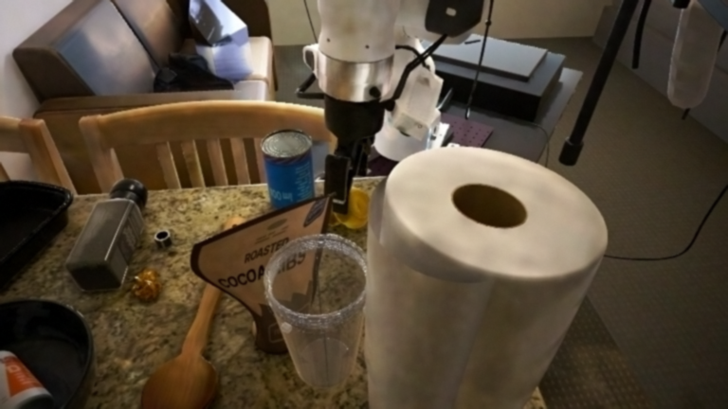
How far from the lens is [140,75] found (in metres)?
1.90

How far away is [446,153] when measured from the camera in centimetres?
33.5

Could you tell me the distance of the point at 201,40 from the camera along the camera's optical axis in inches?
80.23

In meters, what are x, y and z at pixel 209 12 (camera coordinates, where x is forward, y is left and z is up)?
(2.203, 0.774, 0.964)

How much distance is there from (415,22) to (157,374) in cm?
49.0

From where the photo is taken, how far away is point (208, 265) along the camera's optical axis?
1.323 ft

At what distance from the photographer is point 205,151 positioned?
1642 mm

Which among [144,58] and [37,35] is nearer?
[37,35]

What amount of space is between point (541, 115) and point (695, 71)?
1.528 feet

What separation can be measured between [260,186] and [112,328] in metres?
0.31

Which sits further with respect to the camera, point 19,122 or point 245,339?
point 19,122

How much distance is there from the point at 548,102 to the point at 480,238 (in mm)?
1345

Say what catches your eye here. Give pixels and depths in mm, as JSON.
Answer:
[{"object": "blue can", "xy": [283, 169], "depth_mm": 629}, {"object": "crumpled wrapper", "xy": [149, 279], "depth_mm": 571}, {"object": "clear cup", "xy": [314, 308], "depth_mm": 498}, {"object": "wooden spoon", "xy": [180, 383], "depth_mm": 474}, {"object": "white paper towel roll", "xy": [463, 276], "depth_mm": 257}]

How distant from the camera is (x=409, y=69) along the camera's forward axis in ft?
1.70

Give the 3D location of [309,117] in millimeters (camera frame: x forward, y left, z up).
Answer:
(808, 100, 160)

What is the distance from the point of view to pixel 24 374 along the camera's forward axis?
0.44m

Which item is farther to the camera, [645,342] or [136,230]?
[645,342]

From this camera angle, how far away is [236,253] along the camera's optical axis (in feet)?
1.37
